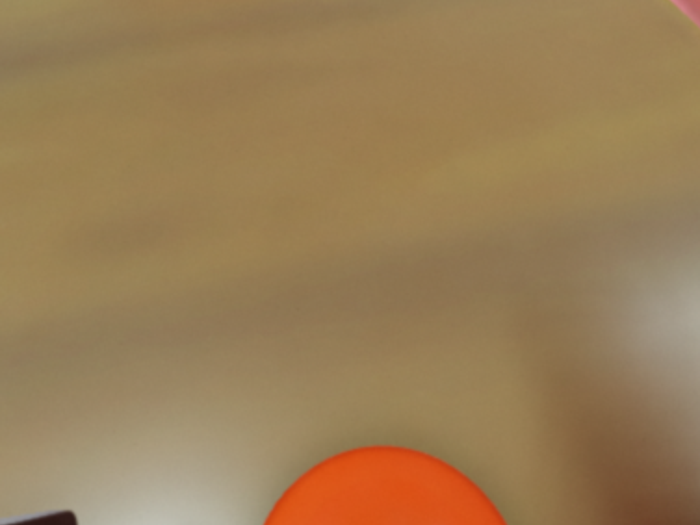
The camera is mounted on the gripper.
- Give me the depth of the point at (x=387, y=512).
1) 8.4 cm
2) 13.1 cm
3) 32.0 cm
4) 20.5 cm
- 1
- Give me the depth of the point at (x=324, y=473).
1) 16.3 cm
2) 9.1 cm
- 2
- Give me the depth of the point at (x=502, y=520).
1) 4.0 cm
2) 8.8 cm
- 2
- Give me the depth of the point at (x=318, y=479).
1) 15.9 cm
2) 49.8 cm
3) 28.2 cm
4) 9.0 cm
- 4
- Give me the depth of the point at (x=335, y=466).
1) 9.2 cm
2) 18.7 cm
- 1
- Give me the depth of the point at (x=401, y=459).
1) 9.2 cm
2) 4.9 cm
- 1
